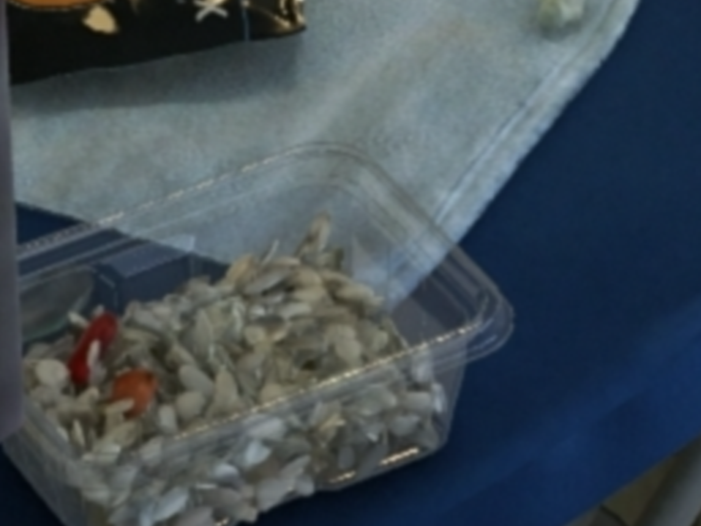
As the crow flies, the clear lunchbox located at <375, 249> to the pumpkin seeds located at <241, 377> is 0.08 m.
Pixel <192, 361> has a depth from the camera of 2.03 m.
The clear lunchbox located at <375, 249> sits 2.07 m from the camera.
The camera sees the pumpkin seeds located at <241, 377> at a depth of 2.03 m.
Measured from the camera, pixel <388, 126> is 2.20 m away.
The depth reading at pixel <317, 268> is 2.08 m.
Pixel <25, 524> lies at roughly 2.02 m from the camera.
